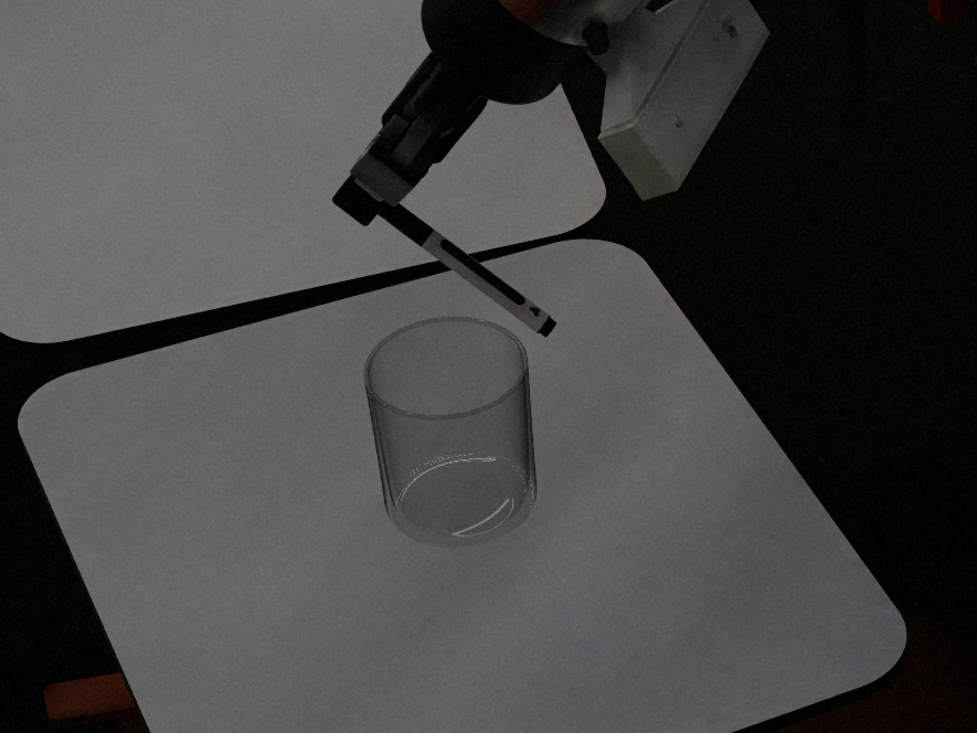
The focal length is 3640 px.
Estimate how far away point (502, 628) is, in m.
1.78
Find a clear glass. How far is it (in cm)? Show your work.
Location: (453, 426)
Endpoints: (438, 318), (471, 546)
Size in the image = √((471 − 438)² + (546 − 318)²) = 230 px
Real size ≈ 11.7 cm
Depth = focal length × real size / size in the image = 3640 × 11.7 / 230 = 185.2 cm
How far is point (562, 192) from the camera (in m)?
2.07
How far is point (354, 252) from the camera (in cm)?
204.1
